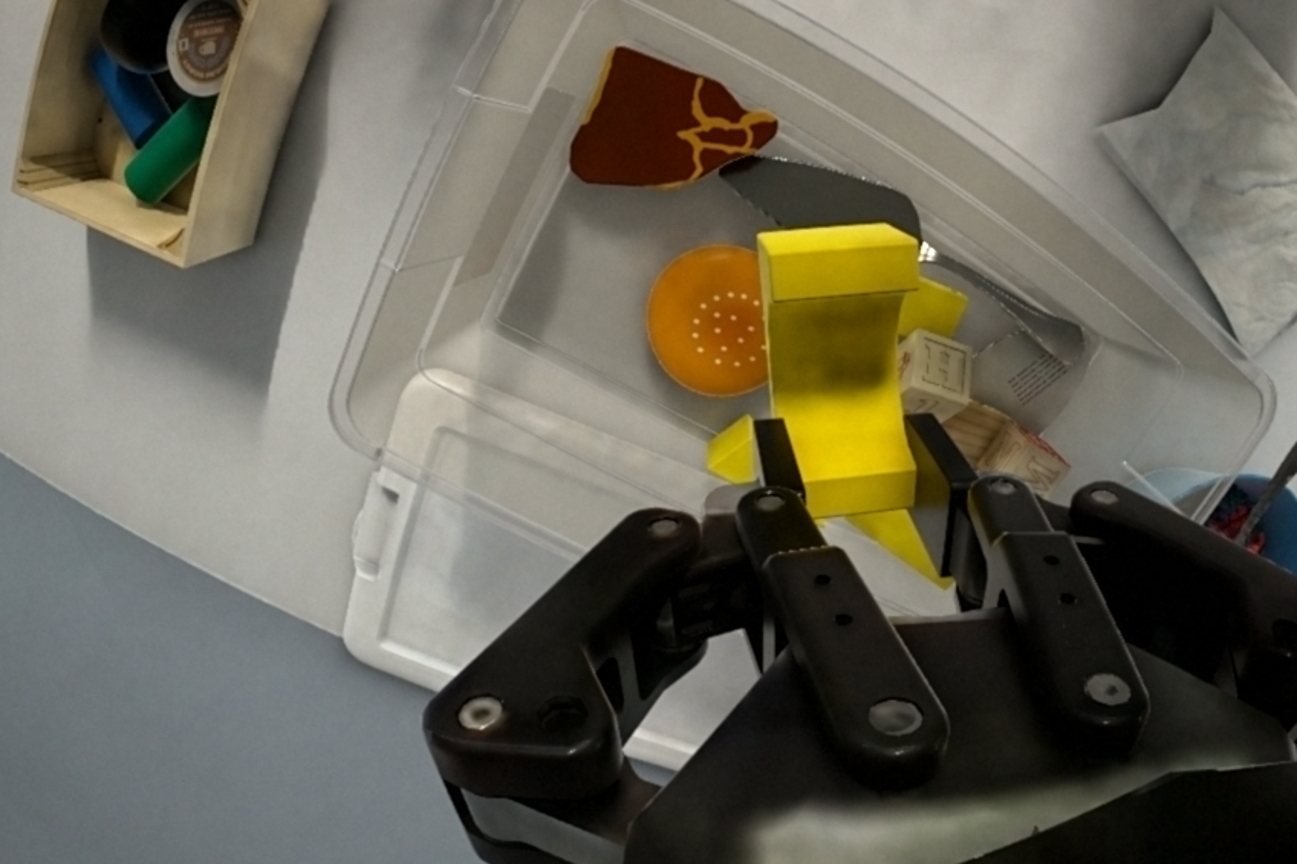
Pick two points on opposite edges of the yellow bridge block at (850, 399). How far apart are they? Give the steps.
Real size ~ 6.2 cm
Edges: (836, 226), (860, 513)
Size in pixels = sqrt((860 - 836)**2 + (513 - 226)**2) = 288 px
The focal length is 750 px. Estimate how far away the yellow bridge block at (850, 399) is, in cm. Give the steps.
Distance = focal length * real size / size in pixels = 750 * 6.2 / 288 = 16.1 cm
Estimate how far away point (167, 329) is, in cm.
34.8
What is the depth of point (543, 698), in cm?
8.4
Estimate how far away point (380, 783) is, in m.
0.350
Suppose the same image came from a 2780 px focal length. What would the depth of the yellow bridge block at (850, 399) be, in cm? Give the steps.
Distance = focal length * real size / size in pixels = 2780 * 6.2 / 288 = 59.8 cm
